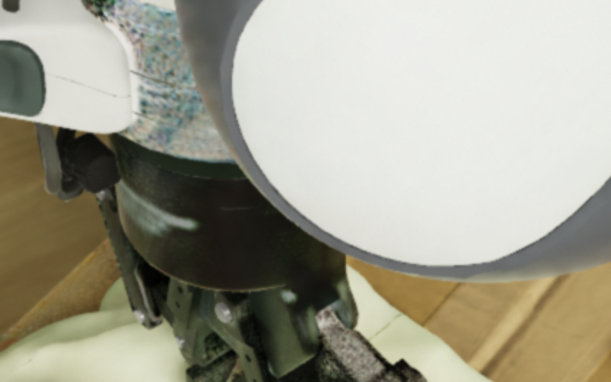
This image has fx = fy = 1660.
estimated depth of the spot at (470, 339) (m) = 0.648
the spot at (610, 189) depth (m) = 0.269
the spot at (567, 42) ↔ the spot at (346, 218) distance (m) = 0.053
the spot at (567, 42) distance from lens (m) = 0.253
the spot at (293, 278) distance from viewpoint (m) = 0.458
the spot at (346, 218) camera depth (m) = 0.285
the spot at (435, 59) → the spot at (610, 189) length (m) = 0.037
